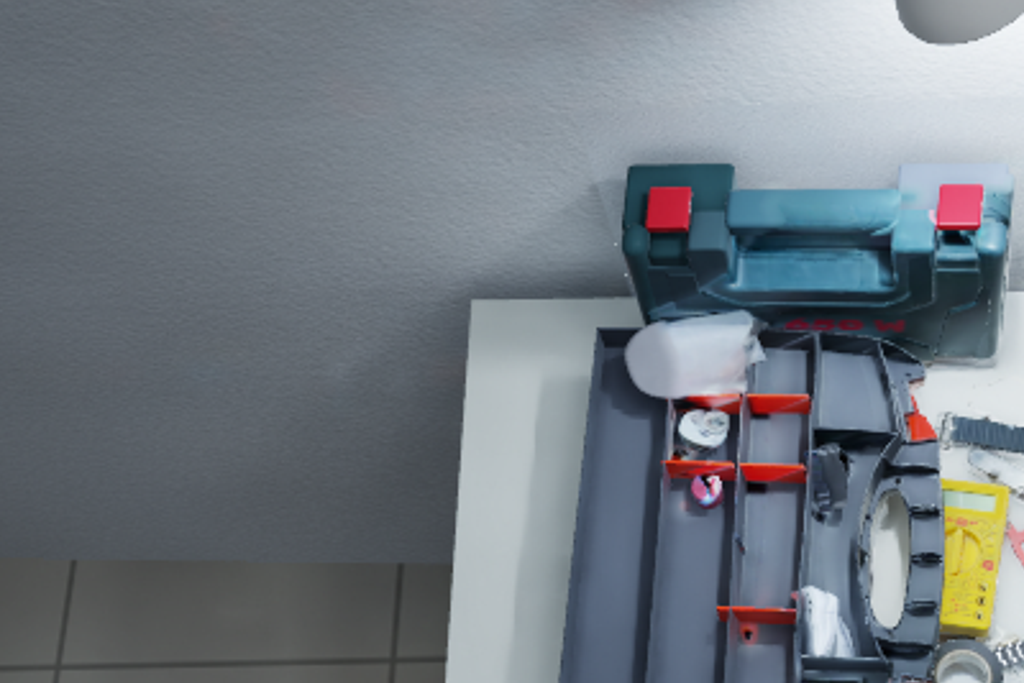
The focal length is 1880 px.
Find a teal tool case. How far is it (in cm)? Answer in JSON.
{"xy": [851, 272], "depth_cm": 148.6}
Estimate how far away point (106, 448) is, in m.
2.145
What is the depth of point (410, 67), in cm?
141.9
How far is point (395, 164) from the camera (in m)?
1.546
